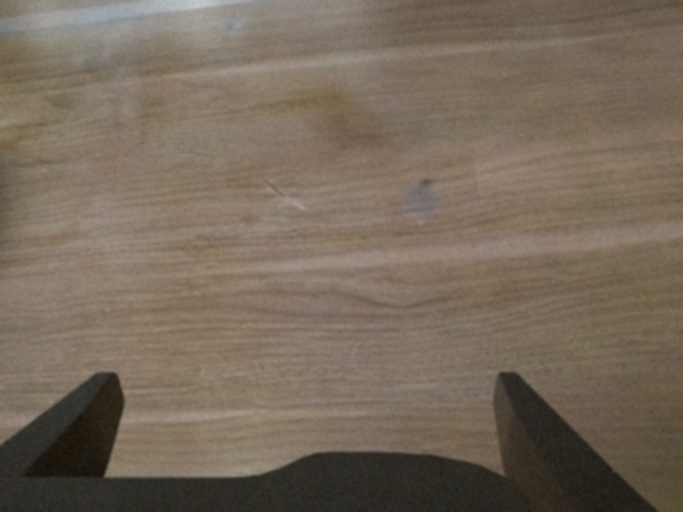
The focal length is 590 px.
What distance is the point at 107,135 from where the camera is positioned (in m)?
0.502

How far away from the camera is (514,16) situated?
481mm

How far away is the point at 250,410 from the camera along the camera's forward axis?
410 mm

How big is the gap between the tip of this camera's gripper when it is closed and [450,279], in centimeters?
29.5

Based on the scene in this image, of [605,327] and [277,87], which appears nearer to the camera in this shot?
[605,327]

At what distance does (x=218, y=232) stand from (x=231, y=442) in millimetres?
156

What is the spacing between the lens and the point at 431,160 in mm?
451

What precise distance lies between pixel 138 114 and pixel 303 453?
312mm

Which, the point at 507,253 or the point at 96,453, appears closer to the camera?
the point at 96,453

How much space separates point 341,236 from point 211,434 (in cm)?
16.8

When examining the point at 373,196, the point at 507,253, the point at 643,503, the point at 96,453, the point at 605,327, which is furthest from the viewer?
the point at 373,196

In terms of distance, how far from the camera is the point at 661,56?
1.478 ft

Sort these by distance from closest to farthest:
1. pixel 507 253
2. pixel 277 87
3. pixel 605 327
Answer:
pixel 605 327, pixel 507 253, pixel 277 87

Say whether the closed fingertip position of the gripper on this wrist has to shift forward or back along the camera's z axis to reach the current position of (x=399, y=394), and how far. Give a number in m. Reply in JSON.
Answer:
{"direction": "forward", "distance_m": 0.262}

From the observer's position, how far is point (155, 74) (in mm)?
515

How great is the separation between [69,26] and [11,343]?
0.292 metres

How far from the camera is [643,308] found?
39.3 centimetres

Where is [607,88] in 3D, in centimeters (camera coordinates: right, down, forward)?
(20.6, -13.0, 44.8)

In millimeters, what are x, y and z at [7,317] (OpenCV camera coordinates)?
(-257, 47, 460)

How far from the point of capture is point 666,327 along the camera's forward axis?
15.21 inches

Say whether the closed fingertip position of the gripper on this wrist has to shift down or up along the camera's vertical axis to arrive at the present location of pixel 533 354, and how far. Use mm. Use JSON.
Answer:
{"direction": "down", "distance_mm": 36}

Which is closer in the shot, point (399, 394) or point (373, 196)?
point (399, 394)

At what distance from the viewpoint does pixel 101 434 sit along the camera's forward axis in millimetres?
127

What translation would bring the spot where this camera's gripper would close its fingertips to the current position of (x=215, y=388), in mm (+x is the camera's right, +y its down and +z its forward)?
(-82, 63, 282)

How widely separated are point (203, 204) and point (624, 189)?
12.54 inches

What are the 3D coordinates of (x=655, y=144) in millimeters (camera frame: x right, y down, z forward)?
(233, -83, 428)

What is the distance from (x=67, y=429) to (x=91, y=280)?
37.3cm
